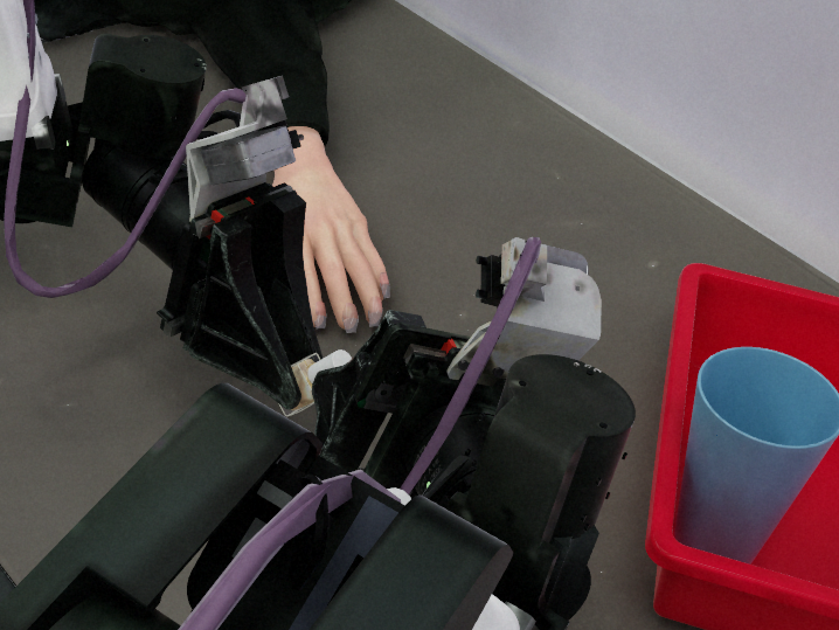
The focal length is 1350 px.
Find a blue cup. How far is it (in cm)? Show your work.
Position in the image: (788, 420)
Edges: (688, 436), (813, 471)
Size in the image = √((813 - 688)² + (471 - 436)²) = 130 px
Real size ≈ 7.5 cm
Distance = focal length × real size / size in the image = 1350 × 7.5 / 130 = 77.9 cm
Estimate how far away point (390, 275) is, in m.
1.085
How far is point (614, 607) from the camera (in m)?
0.844
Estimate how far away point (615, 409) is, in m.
0.576
